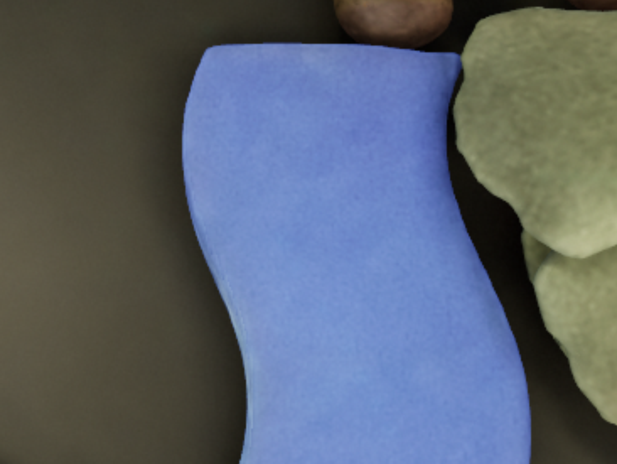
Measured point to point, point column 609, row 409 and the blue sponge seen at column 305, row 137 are 0.089 m apart.
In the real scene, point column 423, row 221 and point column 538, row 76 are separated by 0.042 m, point to point.
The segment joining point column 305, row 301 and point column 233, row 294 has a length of 0.016 m.
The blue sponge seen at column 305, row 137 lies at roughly 0.193 m from the camera.
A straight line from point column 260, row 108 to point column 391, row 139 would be 0.033 m long.
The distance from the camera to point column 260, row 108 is 0.191 m.
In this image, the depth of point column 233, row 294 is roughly 0.182 m.
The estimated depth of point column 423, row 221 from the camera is 0.195 m.
